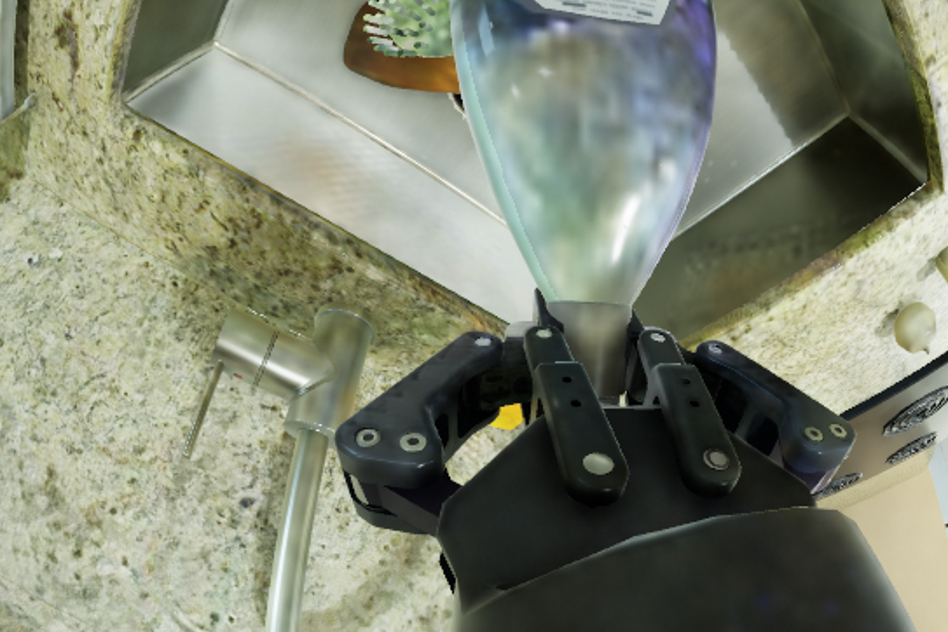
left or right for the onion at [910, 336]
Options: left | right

right

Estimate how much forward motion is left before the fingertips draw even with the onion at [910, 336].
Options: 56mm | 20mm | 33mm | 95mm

95mm

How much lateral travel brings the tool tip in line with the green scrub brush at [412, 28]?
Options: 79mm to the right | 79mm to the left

79mm to the left

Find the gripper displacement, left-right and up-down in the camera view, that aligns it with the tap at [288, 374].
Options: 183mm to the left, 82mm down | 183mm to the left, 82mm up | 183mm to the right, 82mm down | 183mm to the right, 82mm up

183mm to the left, 82mm down

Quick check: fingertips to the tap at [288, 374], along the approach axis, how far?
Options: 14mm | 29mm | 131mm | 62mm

62mm

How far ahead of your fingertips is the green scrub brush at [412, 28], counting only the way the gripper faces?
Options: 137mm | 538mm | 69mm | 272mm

69mm

